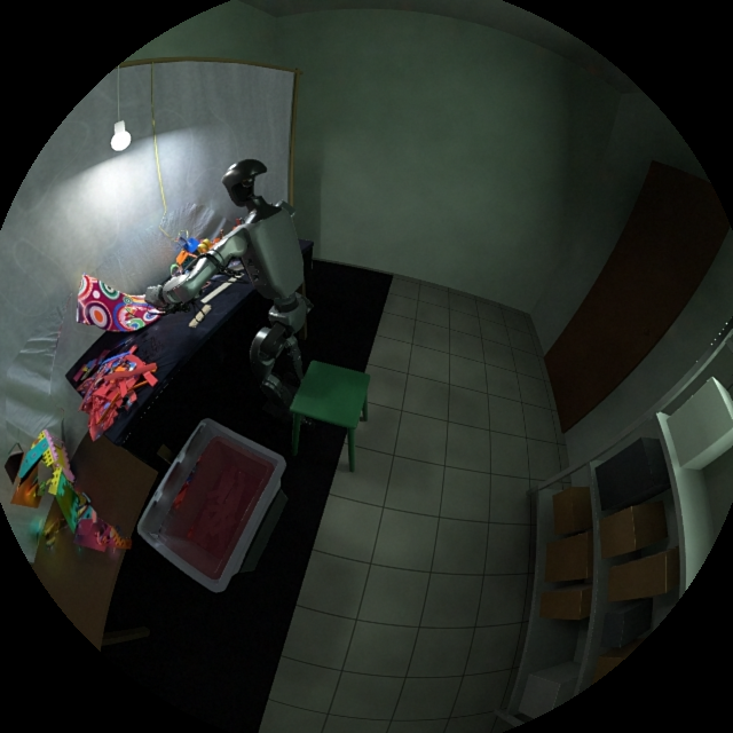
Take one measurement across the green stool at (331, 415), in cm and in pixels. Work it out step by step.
True size ~ 27.7 cm
Endpoints: (290, 406), (358, 422)
Size in the image = sqrt((358 - 290)**2 + (422 - 406)**2) = 70 px
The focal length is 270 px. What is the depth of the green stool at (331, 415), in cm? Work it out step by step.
Distance from the camera = focal length * true size / size in the image = 270 * 27.7 / 70 = 106.8 cm
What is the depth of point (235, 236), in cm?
62.7
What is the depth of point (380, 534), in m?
1.130
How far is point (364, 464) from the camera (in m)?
1.365
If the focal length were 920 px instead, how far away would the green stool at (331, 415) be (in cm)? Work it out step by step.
Distance from the camera = focal length * true size / size in the image = 920 * 27.7 / 70 = 364.1 cm
